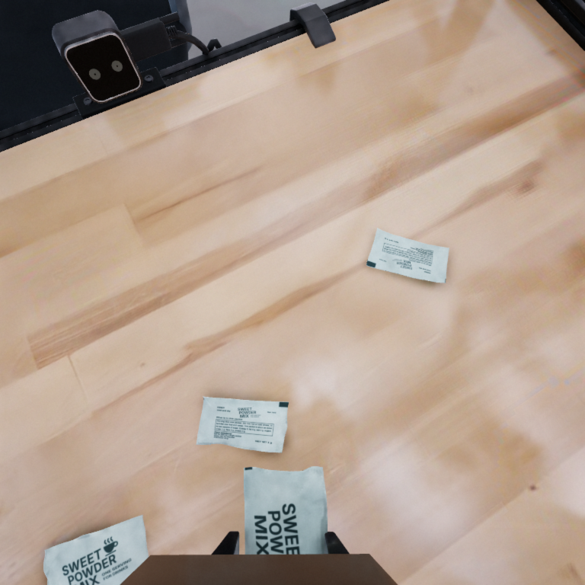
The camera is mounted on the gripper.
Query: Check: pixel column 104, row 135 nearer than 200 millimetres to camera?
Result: No
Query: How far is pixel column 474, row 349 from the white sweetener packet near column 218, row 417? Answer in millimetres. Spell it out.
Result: One hundred ninety-four millimetres
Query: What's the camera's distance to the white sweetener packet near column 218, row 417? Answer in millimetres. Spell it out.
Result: Two hundred eight millimetres
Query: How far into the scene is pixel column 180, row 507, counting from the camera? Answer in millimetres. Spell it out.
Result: One hundred ninety-seven millimetres
